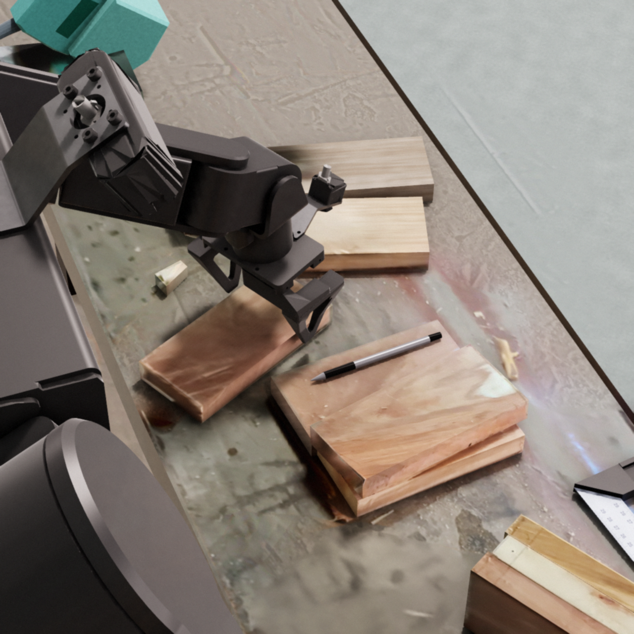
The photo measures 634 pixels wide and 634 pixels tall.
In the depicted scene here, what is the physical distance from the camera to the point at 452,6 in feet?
6.421

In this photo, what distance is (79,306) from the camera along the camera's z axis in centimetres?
272.1

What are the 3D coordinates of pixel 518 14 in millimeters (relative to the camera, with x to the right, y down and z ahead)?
(246, -369, 1947)

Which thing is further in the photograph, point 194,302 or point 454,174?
point 454,174

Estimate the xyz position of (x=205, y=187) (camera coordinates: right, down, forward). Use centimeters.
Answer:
(-9.4, -10.9, 135.1)

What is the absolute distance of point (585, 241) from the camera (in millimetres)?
1662

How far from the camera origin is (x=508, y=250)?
65.02 inches

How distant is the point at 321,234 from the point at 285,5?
44.4cm

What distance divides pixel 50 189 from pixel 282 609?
65.1cm

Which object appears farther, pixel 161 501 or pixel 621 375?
pixel 621 375

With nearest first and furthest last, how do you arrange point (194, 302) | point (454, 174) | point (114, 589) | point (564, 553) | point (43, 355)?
point (114, 589) < point (43, 355) < point (564, 553) < point (194, 302) < point (454, 174)

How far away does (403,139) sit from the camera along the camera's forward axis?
1.738 metres

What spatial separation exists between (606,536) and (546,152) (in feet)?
1.720

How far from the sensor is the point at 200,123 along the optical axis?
5.886 ft

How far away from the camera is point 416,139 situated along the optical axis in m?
1.739

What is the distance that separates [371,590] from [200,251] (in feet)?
1.219

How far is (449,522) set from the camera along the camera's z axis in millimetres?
1406
